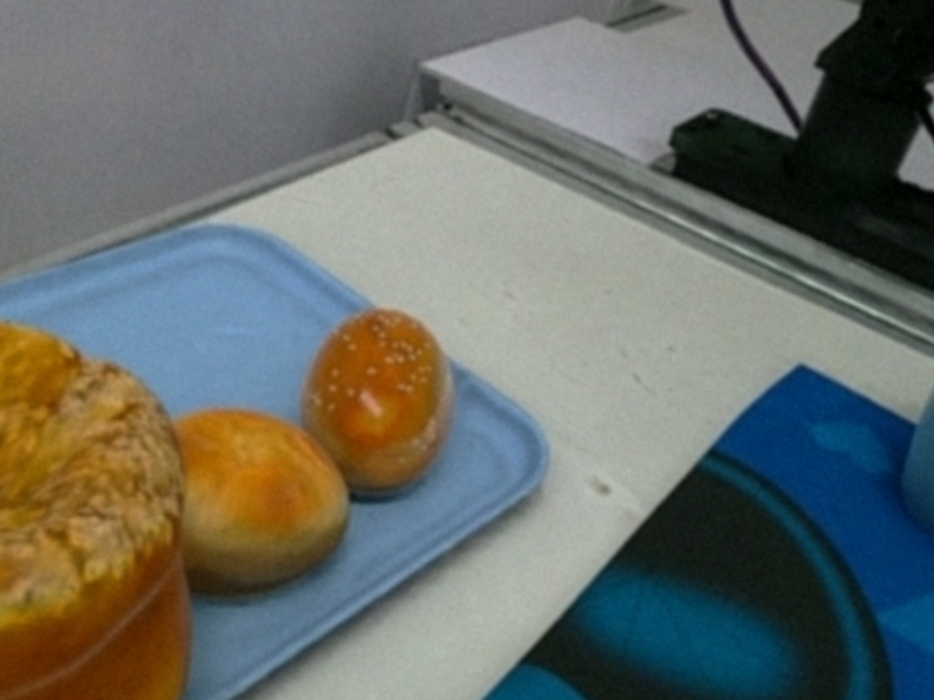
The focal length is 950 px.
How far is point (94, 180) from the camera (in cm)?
51.4
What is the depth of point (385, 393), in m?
0.337
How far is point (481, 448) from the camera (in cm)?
38.2
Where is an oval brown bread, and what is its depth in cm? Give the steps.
Location: (377, 444)
Opposite edges: (331, 333), (431, 467)
Size in the image = sqrt((431 - 331)^2 + (467 - 333)^2) = 167 px
True size: about 6.3 cm
Distance = focal length * true size / size in the image = 950 * 6.3 / 167 = 35.8 cm
